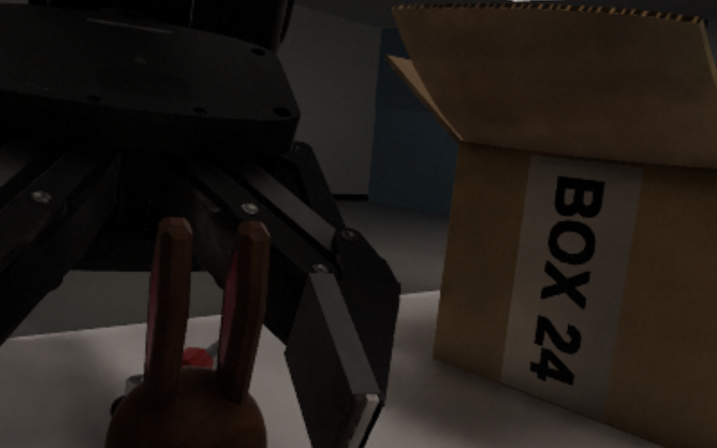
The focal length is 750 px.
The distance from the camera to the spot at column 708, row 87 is 21.3 centimeters.
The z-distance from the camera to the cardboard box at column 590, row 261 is 28.5 centimeters.
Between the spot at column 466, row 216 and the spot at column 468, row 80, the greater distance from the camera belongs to the spot at column 466, row 216.
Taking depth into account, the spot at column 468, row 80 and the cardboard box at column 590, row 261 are 8.4 centimeters apart.
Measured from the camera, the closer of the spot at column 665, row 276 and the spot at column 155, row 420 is the spot at column 155, row 420.
